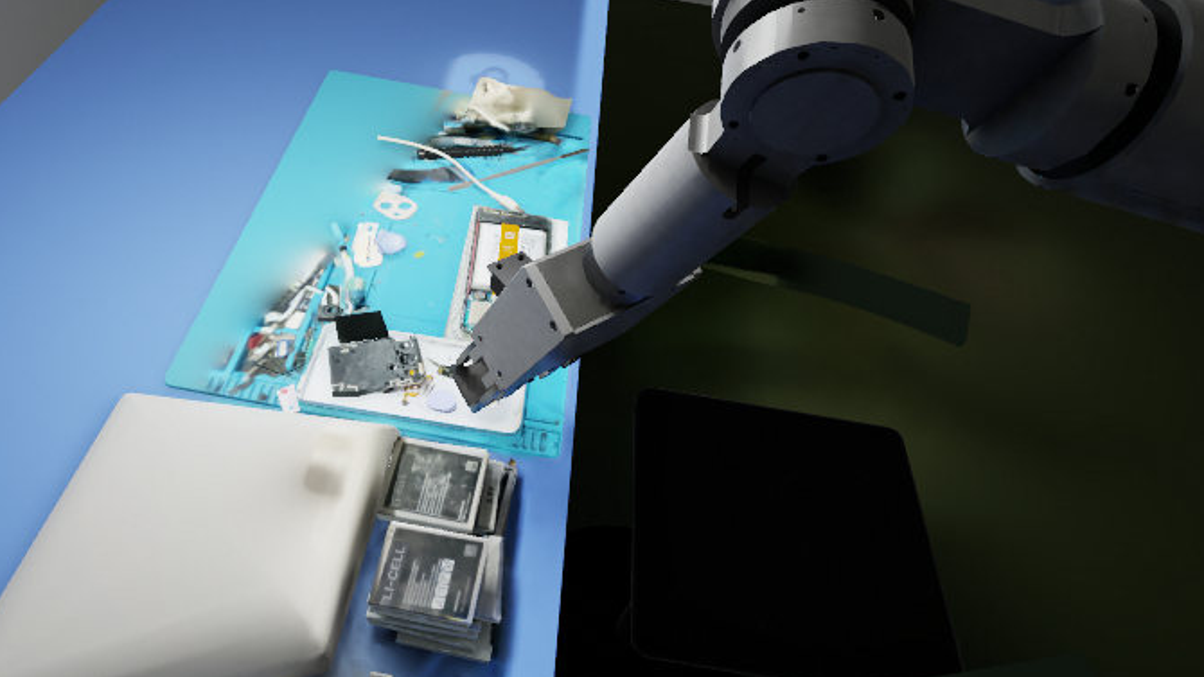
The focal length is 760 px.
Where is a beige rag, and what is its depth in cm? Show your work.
Location: (487, 103)
Opposite edges: (469, 105), (571, 105)
Apparent size = 571 - 469 = 102 px
True size ≈ 11.1 cm
Depth = focal length * true size / apparent size = 760 * 11.1 / 102 = 82.7 cm
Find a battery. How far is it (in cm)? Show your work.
Location: (412, 496)
Opposite edges: (386, 475), (481, 493)
Apparent size = sqrt((481 - 386)^2 + (493 - 475)^2) = 97 px
True size ≈ 6.1 cm
Depth = focal length * true size / apparent size = 760 * 6.1 / 97 = 47.8 cm
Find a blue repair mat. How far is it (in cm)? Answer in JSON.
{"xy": [331, 157], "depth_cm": 76.0}
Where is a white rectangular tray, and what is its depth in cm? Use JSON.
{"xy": [433, 349], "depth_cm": 61.2}
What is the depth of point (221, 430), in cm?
50.1
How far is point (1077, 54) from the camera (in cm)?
25.0
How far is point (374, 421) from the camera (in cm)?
56.4
